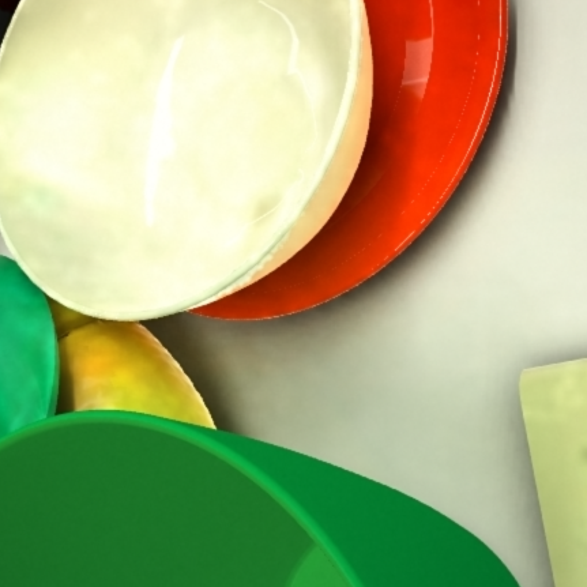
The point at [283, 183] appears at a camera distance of 175 mm.
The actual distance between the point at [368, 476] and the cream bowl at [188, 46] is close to 96 mm.
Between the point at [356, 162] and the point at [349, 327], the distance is 34 mm.
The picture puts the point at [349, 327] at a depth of 169 mm.
